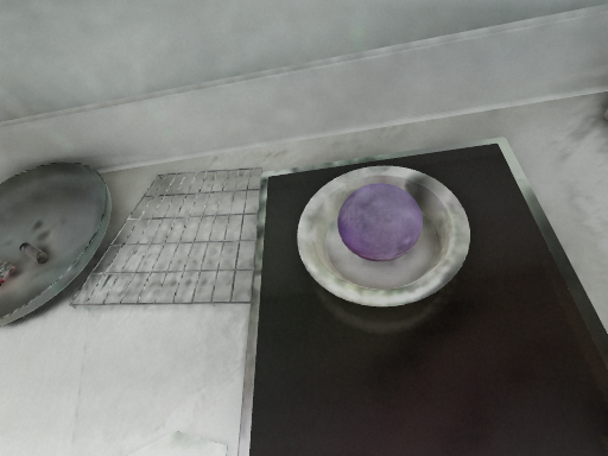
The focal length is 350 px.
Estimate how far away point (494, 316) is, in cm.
30.7
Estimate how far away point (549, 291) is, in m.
0.310
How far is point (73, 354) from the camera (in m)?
0.372
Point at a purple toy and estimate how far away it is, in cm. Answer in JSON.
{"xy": [396, 214], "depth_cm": 31.0}
